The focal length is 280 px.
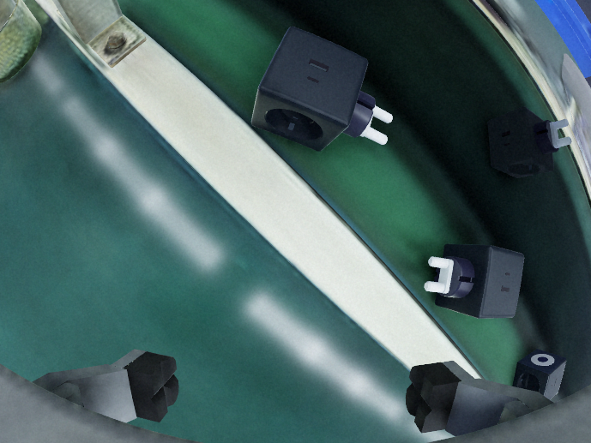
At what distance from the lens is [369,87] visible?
22.5cm

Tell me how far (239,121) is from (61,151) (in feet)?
0.488

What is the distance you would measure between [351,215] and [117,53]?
0.232 metres

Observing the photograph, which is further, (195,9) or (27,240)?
(195,9)

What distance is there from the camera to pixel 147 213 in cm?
18.3

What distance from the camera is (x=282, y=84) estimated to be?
14.7 centimetres

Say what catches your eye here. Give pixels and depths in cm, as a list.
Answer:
- cream upright post (105, 24): 16.3 cm
- black socket cube (303, 70): 15.0 cm

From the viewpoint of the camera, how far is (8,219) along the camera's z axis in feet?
0.498

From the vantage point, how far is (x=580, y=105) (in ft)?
1.139

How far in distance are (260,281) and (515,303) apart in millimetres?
214

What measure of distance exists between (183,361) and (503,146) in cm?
35.6

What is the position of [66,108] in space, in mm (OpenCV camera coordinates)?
(-189, -96, 168)

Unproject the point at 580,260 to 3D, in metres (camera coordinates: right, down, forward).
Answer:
(0.500, 0.062, 0.315)

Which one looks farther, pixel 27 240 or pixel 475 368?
pixel 475 368

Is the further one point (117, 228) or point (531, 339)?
point (531, 339)

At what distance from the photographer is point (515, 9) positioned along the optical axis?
1.063ft

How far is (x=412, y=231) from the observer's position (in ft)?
0.743

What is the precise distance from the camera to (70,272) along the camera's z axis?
16.6 centimetres
